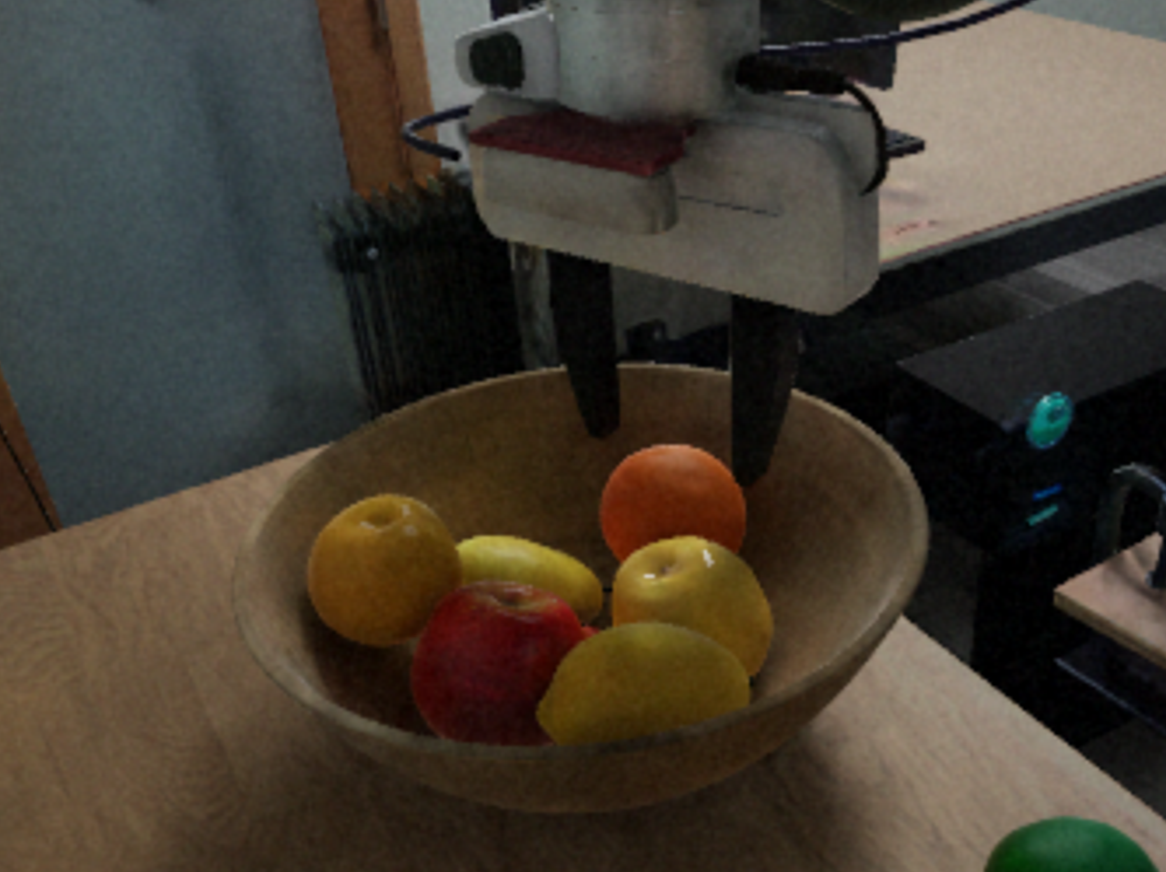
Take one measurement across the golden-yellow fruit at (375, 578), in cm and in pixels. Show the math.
Real size ≈ 7.1 cm
Endpoints: (329, 624), (437, 517)
Size in the image = √((437 - 329)² + (624 - 517)²) = 152 px
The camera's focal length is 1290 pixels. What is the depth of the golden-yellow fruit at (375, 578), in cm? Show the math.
Distance from the camera = focal length · real size / size in the image = 1290 · 7.1 / 152 = 60.3 cm
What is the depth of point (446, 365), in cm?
217.1
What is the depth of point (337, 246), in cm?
199.8
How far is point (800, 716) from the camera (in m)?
0.505
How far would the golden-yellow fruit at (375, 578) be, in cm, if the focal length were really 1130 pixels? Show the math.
Distance from the camera = focal length · real size / size in the image = 1130 · 7.1 / 152 = 52.8 cm
